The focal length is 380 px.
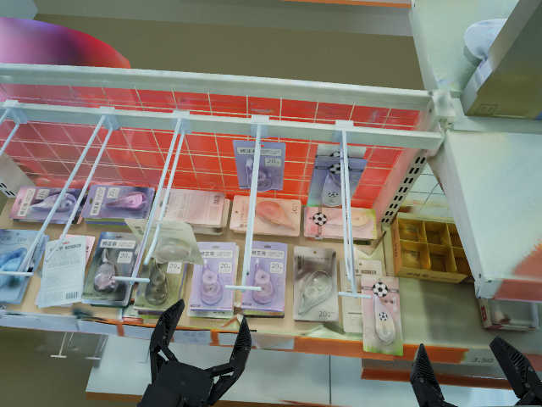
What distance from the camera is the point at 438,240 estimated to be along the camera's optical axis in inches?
35.67

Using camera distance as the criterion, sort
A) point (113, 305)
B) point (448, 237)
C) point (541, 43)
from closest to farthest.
point (541, 43) → point (113, 305) → point (448, 237)

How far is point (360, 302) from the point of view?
31.92 inches

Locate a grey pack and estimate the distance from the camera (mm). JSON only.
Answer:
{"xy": [313, 285], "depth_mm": 794}

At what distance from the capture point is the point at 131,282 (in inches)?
17.73

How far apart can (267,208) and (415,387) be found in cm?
49.3

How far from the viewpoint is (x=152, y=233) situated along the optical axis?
569 mm

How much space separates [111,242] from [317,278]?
17.71 inches

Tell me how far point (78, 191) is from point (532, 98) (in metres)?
0.93

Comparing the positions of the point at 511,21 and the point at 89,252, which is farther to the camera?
the point at 89,252

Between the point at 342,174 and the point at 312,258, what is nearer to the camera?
the point at 342,174

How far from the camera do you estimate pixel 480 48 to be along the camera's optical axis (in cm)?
65.6

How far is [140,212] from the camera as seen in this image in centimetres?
86.6

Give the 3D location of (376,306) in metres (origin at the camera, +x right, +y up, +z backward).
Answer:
(0.218, -0.213, -0.794)

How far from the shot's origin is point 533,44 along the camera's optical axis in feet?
1.69

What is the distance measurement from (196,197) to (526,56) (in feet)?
2.15

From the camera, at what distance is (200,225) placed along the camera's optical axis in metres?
0.86

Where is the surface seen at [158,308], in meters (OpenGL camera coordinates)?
(-0.222, -0.207, -0.759)
